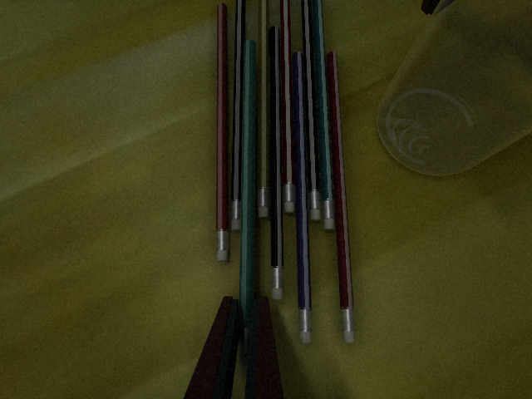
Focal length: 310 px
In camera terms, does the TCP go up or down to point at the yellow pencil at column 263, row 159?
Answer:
Up.
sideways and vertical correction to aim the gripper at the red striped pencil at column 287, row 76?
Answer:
2.4 centimetres right / 12.1 centimetres up.
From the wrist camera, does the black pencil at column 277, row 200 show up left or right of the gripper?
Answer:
Right.
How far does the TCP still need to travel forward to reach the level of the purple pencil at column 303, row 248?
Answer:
3.4 centimetres.
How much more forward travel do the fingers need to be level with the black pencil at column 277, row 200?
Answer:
4.8 centimetres.
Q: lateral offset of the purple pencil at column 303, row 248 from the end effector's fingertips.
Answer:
3.1 centimetres right.
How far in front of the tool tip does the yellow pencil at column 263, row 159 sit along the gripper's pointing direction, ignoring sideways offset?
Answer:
6.0 centimetres.
